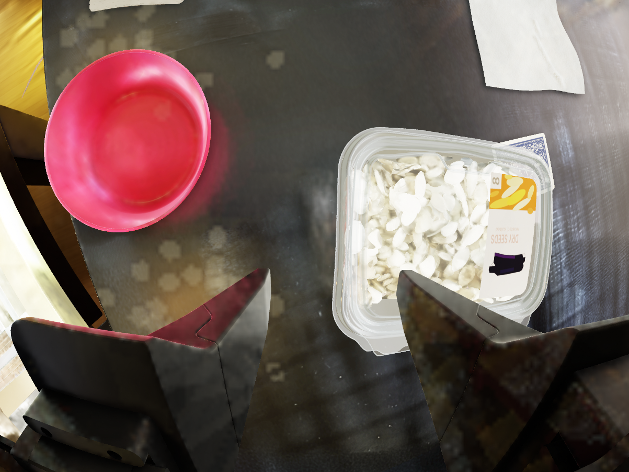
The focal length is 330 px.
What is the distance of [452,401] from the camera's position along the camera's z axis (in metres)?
0.070

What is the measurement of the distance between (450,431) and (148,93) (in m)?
0.268

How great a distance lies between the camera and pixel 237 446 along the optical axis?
0.231 ft

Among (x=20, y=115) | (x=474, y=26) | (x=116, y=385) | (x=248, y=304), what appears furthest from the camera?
(x=20, y=115)

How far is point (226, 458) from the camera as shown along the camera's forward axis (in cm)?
6.2

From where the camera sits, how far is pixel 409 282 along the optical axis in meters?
0.098

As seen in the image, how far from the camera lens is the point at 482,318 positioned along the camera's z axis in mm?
69

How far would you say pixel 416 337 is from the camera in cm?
9.2

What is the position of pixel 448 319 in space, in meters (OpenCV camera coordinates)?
(0.033, 0.020, 0.074)

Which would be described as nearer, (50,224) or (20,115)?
(20,115)

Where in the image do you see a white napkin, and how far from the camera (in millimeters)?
[524, 52], 275 millimeters

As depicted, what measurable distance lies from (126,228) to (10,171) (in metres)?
0.245

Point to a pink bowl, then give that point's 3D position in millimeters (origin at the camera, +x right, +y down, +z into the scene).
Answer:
(106, 146), at (-159, -68, 213)

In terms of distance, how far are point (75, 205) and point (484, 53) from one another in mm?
376

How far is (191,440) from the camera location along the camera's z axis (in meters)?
0.045

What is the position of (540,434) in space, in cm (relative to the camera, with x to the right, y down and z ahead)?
(4.1, 3.6, 4.3)

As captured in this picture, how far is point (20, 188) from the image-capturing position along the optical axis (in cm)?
26.6

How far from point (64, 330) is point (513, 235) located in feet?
0.827

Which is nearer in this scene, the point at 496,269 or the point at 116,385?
the point at 116,385
